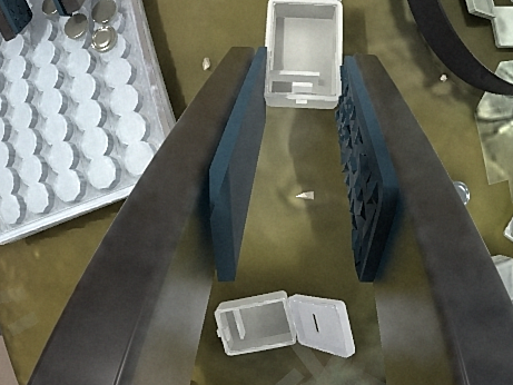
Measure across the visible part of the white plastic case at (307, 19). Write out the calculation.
True span: about 1.9 cm
Opposite edges: (267, 18), (342, 20)
Apparent span = sqrt((342 - 267)^2 + (20 - 18)^2) = 75 px
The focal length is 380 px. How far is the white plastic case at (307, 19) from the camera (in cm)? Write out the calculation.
Depth = focal length * true span / apparent span = 380 * 1.9 / 75 = 9.6 cm
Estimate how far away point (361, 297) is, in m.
0.138
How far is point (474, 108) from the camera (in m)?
0.145
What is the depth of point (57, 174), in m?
0.131
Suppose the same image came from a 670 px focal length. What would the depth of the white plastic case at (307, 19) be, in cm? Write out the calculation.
Depth = focal length * true span / apparent span = 670 * 1.9 / 75 = 17.0 cm
